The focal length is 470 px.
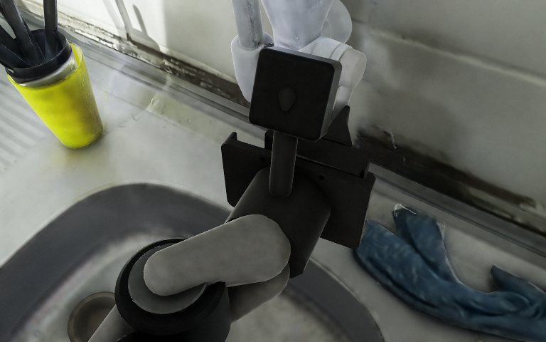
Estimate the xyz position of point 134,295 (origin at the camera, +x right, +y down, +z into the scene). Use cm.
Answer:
(-7.0, 6.2, 23.7)

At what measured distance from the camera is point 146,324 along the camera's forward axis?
0.757 feet

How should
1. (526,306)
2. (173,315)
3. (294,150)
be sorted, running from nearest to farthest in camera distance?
(173,315), (294,150), (526,306)

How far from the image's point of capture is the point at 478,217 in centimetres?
46.3

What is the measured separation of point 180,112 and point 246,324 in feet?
0.880

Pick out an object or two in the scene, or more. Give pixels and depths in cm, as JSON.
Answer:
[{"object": "white tap spout", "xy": [252, 38], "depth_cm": 31.4}, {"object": "dark utensil", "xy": [9, 6], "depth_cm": 48.9}, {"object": "blue cloth", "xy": [414, 253], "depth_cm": 44.8}, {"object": "yellow cup", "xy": [45, 73], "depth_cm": 48.2}]

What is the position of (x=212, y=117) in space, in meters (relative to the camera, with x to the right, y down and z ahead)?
(-0.074, -0.064, 0.573)

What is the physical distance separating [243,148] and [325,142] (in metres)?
0.053

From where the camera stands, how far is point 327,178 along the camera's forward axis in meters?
0.290

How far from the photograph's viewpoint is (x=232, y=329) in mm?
537

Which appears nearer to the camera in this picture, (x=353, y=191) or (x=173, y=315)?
(x=173, y=315)

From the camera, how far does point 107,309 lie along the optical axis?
21.87 inches

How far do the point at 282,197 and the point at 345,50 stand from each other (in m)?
0.140

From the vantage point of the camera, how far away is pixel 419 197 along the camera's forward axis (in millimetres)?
486

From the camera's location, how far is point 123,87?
2.073ft

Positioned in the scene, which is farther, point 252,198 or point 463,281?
point 463,281

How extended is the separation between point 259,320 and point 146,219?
7.40 inches

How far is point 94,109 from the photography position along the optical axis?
56.0cm
